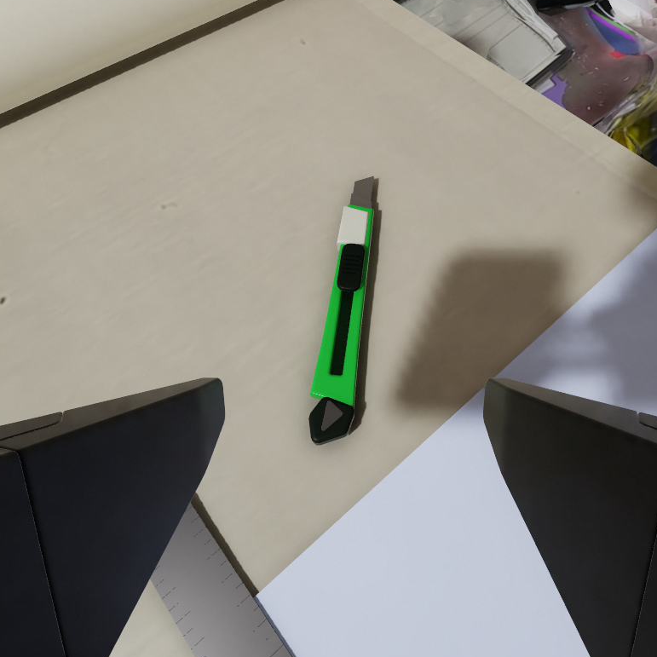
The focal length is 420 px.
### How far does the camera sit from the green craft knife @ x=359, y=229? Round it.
22 centimeters

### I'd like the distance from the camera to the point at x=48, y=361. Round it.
21 centimeters

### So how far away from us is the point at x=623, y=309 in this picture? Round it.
20 centimeters

